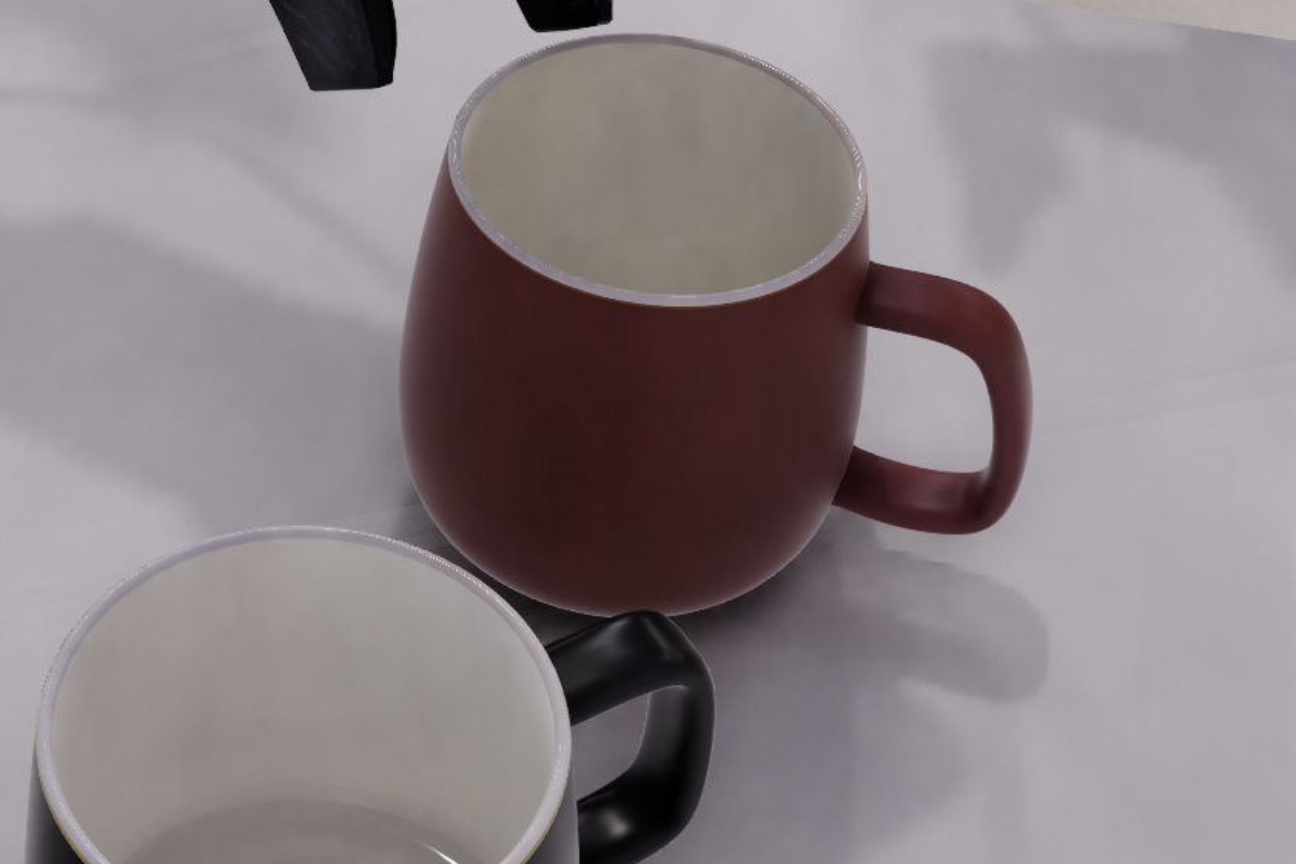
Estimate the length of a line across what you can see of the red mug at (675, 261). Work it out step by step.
Actual size ~ 11.1 cm
Endpoints: (612, 34), (764, 580)
Size in the image = sqrt((764 - 612)**2 + (580 - 34)**2) = 567 px
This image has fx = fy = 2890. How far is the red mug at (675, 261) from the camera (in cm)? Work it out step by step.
Distance from the camera = focal length * actual size / size in the image = 2890 * 11.1 / 567 = 56.6 cm
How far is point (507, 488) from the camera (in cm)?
54.6
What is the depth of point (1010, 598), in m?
0.585
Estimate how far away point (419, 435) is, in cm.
56.2
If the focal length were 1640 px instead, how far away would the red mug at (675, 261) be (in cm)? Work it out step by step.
Distance from the camera = focal length * actual size / size in the image = 1640 * 11.1 / 567 = 32.1 cm
